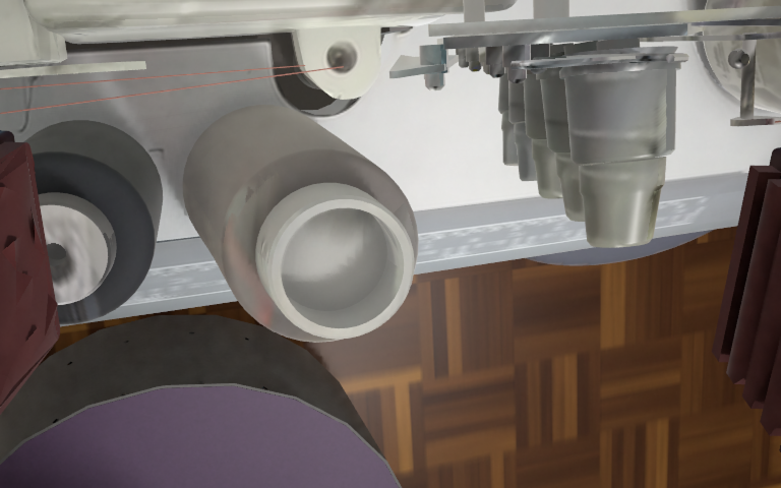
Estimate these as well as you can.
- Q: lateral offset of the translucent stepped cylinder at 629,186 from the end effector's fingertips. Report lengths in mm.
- Right: 48 millimetres
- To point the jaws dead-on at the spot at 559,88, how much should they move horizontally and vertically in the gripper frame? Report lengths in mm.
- Right: 39 millimetres, then down: 10 millimetres
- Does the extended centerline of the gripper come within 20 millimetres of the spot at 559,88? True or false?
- False
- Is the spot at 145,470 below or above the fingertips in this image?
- Below
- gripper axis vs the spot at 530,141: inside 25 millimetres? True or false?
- False
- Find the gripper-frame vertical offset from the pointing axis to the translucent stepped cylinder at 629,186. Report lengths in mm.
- Down: 22 millimetres
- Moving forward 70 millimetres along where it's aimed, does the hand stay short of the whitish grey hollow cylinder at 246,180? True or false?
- True
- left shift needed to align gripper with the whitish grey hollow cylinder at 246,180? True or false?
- True
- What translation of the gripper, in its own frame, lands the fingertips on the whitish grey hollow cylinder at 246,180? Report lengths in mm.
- Left: 45 millimetres, then down: 47 millimetres, then forward: 159 millimetres
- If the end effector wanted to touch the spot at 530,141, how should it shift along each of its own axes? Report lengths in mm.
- Right: 43 millimetres, then down: 40 millimetres, then forward: 175 millimetres
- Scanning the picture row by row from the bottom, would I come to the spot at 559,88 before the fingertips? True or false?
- False
